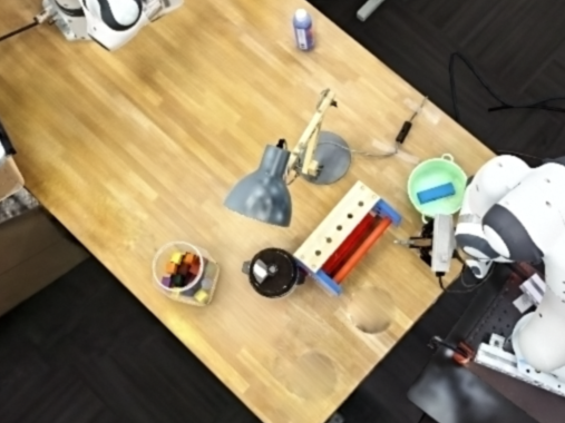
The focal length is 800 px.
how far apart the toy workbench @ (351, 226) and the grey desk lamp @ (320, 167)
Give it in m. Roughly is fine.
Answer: Around 0.2 m.
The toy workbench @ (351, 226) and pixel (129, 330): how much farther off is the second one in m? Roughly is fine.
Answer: Around 0.9 m deeper.
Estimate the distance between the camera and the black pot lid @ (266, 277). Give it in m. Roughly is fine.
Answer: I'd estimate 2.0 m.
